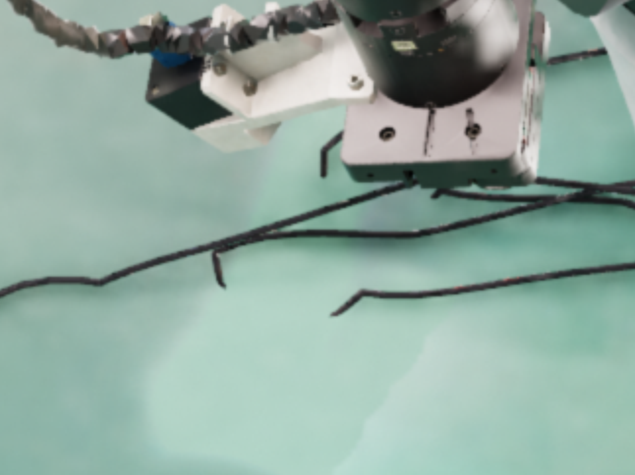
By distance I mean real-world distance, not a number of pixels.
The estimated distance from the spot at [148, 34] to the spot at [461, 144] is 122 millimetres.
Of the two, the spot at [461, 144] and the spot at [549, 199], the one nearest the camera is the spot at [461, 144].
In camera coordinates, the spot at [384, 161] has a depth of 836 millimetres.
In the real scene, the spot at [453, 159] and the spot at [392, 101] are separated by 35 millimetres, point to point.
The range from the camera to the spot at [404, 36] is 801 millimetres.
